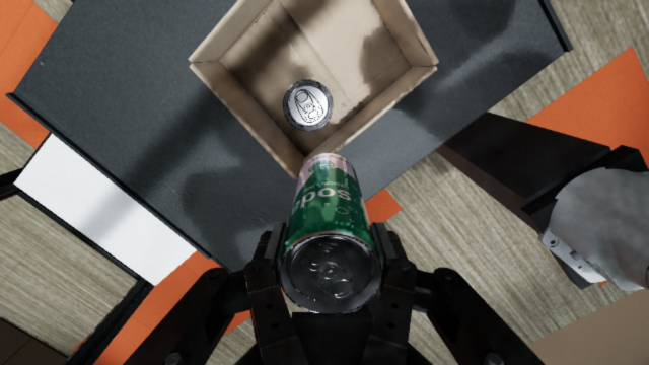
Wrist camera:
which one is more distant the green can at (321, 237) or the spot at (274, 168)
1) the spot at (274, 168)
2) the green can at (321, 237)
1
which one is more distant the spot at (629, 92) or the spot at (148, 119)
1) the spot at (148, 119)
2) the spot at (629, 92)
2
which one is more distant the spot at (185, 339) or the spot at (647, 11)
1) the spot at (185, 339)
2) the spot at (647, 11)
2
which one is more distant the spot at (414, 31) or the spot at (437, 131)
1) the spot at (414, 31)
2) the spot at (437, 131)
2
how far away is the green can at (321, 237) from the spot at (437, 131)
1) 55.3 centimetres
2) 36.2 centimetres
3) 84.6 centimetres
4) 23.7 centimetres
2
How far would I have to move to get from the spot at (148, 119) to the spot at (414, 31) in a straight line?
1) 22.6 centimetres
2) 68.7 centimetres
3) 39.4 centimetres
3
